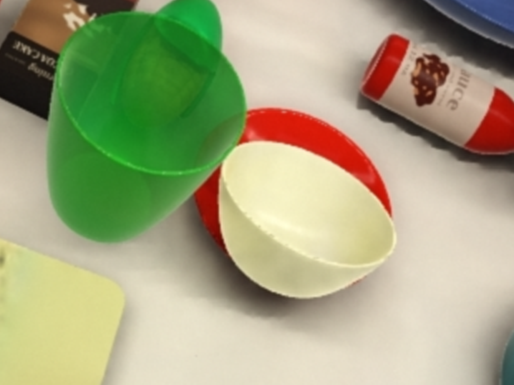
the green container at pixel (148, 153) - width:
4in
3D distance between the green container at pixel (148, 153) and the cream bowl at pixel (299, 198):
3in
